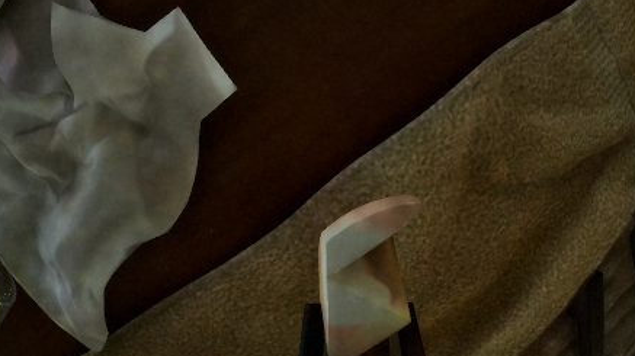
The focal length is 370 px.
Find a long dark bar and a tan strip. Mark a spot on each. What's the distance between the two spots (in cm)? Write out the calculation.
Long dark bar: at (589, 300), depth ≈ 19.9 cm
Tan strip: at (350, 304), depth ≈ 9.6 cm
Difference across the image ≈ 17.4 cm
Depth difference = 19.9 - 9.6 = 10.3 cm
Total distance = sqrt(difference across the image^2 + depth difference^2) = sqrt(17.4^2 + 10.3^2) = 20.2 cm
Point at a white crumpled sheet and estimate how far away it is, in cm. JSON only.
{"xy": [37, 173], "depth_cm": 12.4}
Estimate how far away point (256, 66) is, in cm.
15.7
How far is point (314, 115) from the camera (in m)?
0.166
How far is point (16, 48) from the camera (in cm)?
12.4
